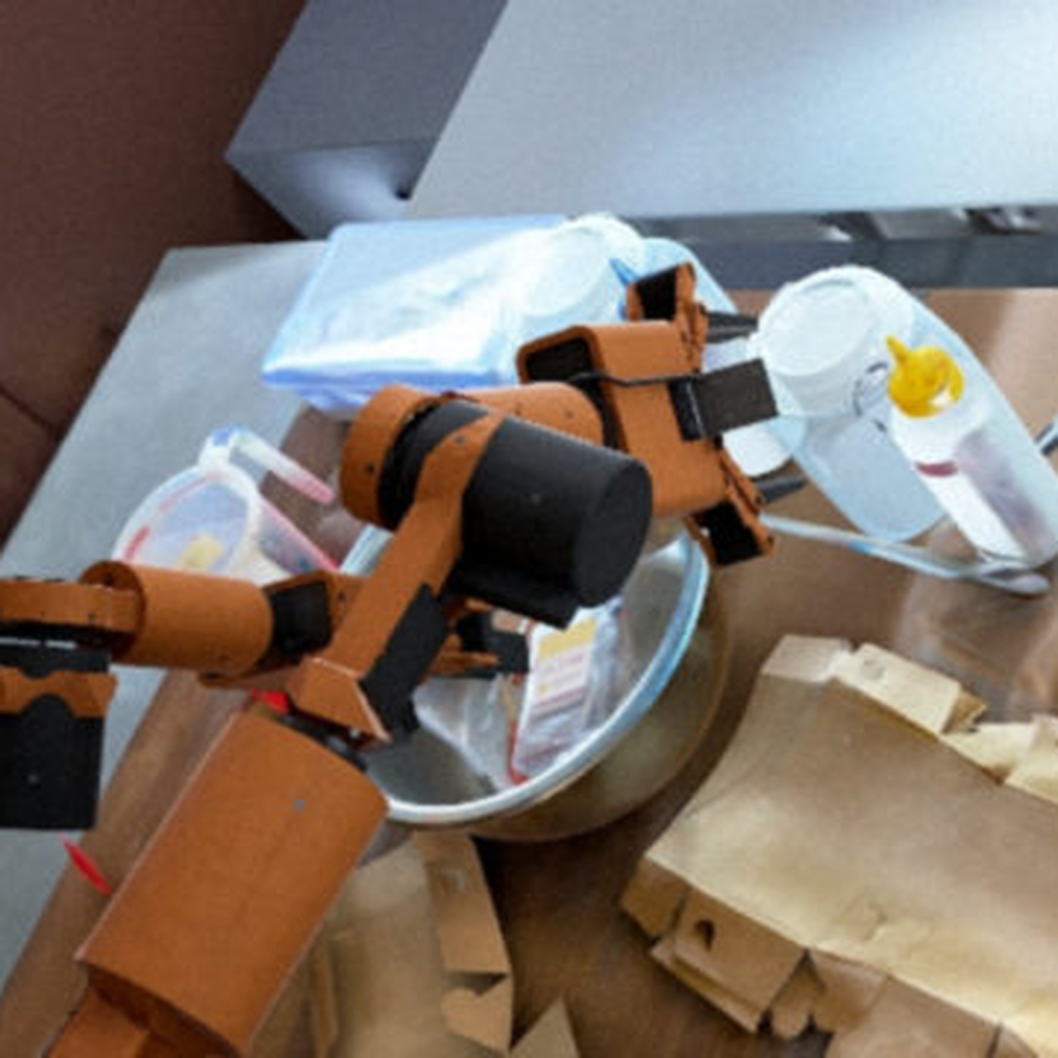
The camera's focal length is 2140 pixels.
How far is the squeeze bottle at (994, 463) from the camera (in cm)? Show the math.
Real span ≈ 5.4 cm
Edges: (943, 503), (1031, 436)
Apparent span = sqrt((1031 - 943)^2 + (503 - 436)^2) = 111 px
Distance from the camera = focal length * real span / apparent span = 2140 * 5.4 / 111 = 104.1 cm
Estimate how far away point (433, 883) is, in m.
1.17
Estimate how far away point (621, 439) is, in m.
0.87
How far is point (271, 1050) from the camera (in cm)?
120.2
